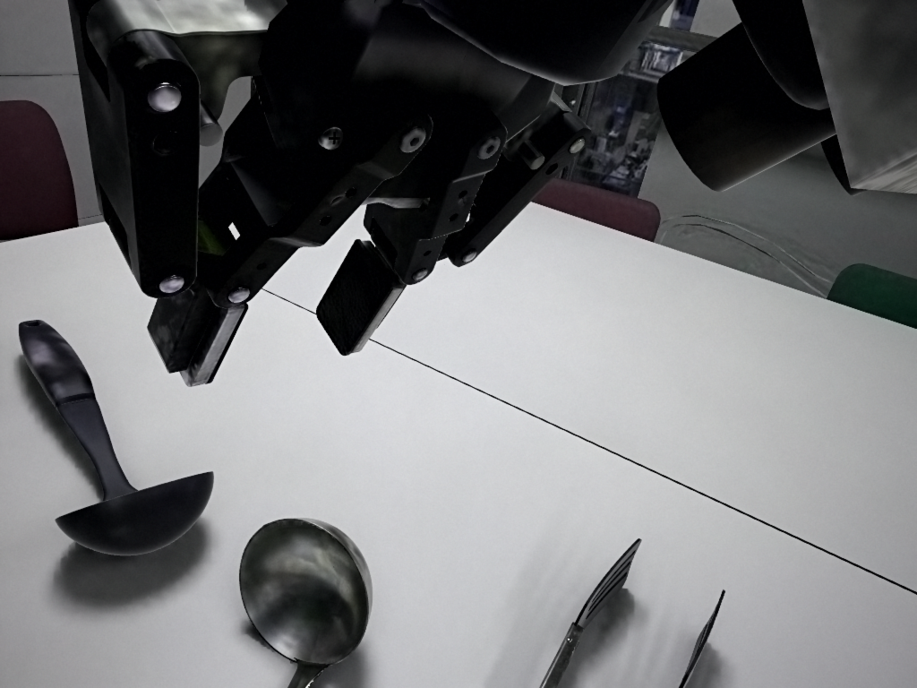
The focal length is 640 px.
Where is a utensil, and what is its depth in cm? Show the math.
Position in the image: (321, 594)
Endpoints: (269, 522), (346, 658)
Apparent span = √((346 - 269)² + (658 - 522)²) = 156 px
Real span ≈ 9.1 cm
Distance from the camera = focal length × real span / apparent span = 640 × 9.1 / 156 = 37.3 cm
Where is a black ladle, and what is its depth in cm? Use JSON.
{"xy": [135, 517], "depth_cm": 39.0}
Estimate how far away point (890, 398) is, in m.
0.856
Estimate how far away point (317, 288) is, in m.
0.835
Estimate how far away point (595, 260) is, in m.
1.134
